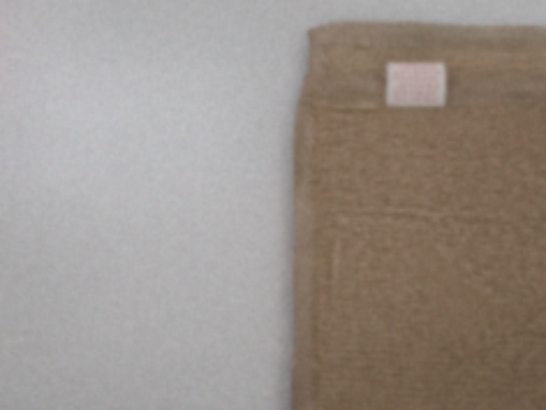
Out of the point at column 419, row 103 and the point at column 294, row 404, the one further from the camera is the point at column 419, row 103.
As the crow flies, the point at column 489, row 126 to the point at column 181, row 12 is 17 centimeters.
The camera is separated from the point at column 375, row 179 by 21 centimeters.
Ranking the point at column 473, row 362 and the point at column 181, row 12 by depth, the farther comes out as the point at column 181, row 12.
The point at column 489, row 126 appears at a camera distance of 21 centimeters.
